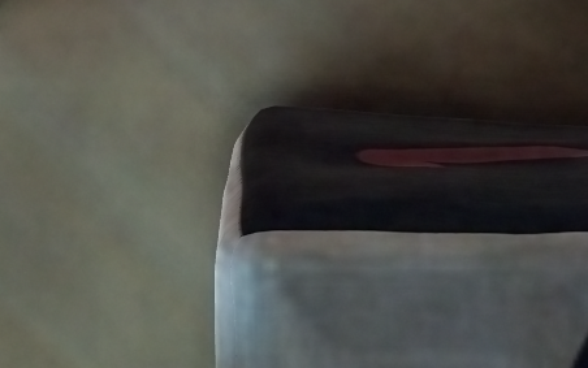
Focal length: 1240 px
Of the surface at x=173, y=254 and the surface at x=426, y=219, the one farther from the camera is the surface at x=173, y=254.
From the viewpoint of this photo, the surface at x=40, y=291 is 214 millimeters away.
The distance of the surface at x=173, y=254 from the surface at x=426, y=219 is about 85 millimeters.
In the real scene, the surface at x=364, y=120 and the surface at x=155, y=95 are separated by 37 millimeters, point to point.
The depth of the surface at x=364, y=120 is 192 millimeters.
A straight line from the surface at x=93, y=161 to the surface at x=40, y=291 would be 25 millimeters long.
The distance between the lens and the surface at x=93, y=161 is 209 millimeters.
